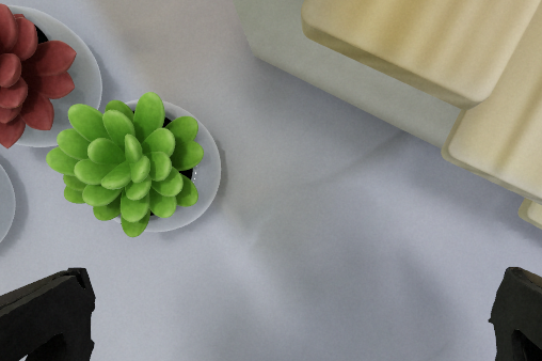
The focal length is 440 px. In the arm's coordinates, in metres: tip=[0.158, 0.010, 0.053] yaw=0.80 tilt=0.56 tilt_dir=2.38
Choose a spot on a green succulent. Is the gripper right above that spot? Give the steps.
Green succulent: pixel (159, 181)
Going straight down, the gripper lands at: (305, 243)
Gap right in the picture ≈ -0.062 m
Gap up in the picture ≈ 0.031 m
Picture right, in the arm's axes = (cos(yaw), sin(yaw)) = (cos(0.80), sin(0.80)) = (0.697, 0.717)
Picture up, in the arm's axes = (-sin(yaw), cos(yaw)) = (-0.717, 0.697)
Move = gap right · picture right + gap up · picture up = -0.062 · (0.697, 0.717) + 0.031 · (-0.717, 0.697) = (-0.065, -0.023) m
Goal = tip + move = (0.158, 0.010) + (-0.065, -0.023) = (0.093, -0.013) m
Length of the move = √((-0.065)² + (-0.023)²) = 0.069 m
Lined up (within 0.02 m)? 0.069 ≥ 0.02, so no
